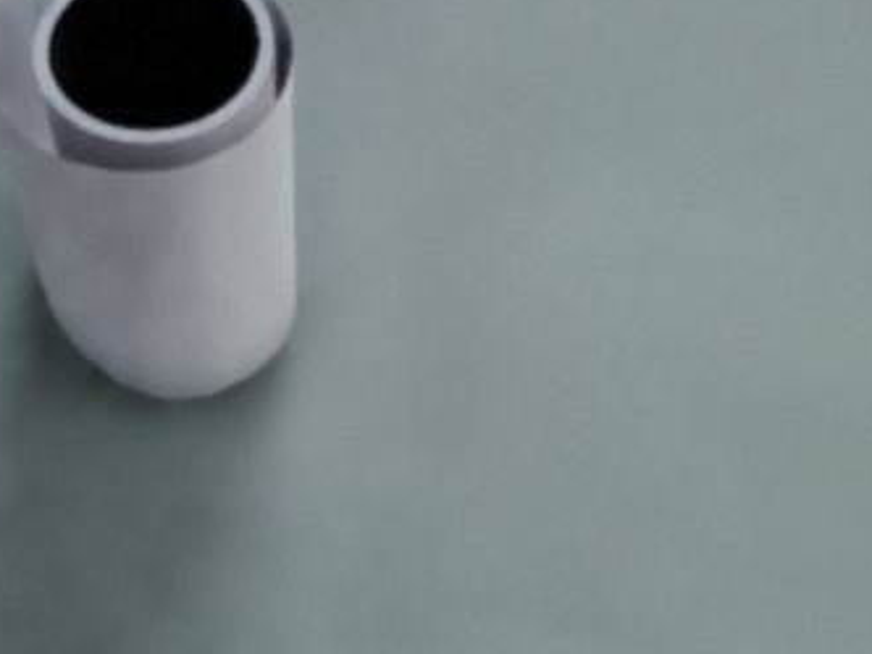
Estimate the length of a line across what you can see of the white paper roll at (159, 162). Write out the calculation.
Real size ≈ 3.3 cm
Opposite edges: (8, 166), (291, 160)
Size in pixels = √((291 - 8)² + (166 - 160)²) = 283 px
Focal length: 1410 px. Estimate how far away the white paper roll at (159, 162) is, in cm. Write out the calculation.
Depth = focal length × real size / size in pixels = 1410 × 3.3 / 283 = 16.4 cm
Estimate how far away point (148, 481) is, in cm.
19.5
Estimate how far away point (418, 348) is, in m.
0.205
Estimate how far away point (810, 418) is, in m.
0.197
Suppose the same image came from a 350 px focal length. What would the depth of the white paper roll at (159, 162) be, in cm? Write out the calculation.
Depth = focal length × real size / size in pixels = 350 × 3.3 / 283 = 4.1 cm
